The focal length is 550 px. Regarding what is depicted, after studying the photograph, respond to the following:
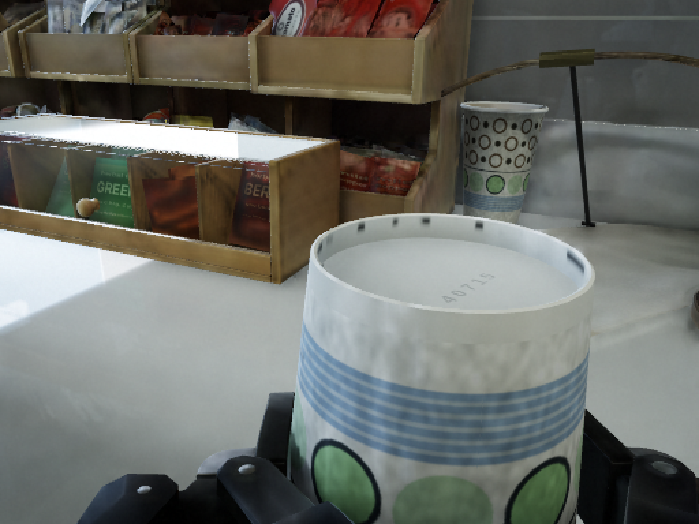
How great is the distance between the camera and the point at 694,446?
0.850ft

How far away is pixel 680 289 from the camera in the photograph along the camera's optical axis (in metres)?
0.419

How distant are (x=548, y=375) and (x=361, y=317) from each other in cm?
3.6

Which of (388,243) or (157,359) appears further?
(157,359)

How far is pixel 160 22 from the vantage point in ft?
1.961

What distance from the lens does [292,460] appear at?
0.129m

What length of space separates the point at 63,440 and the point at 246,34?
438mm

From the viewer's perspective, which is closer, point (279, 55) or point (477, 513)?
point (477, 513)

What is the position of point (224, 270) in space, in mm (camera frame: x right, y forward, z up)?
(-100, 439, -7)

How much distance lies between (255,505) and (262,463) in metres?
0.014

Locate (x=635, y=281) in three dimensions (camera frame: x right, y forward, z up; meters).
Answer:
(0.227, 0.436, -0.016)

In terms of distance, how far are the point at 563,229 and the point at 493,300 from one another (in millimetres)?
498

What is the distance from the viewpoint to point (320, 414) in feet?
0.373

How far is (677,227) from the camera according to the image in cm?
57.6

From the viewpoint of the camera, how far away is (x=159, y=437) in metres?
0.257

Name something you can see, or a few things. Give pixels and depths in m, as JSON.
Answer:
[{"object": "paper cup", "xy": [501, 176], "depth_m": 0.555}, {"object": "wooden tea box", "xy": [149, 204], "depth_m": 0.448}]

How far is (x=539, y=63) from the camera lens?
459mm

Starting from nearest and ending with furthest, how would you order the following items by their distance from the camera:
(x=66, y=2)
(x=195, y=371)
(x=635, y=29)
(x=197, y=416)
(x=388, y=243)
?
1. (x=388, y=243)
2. (x=197, y=416)
3. (x=195, y=371)
4. (x=635, y=29)
5. (x=66, y=2)
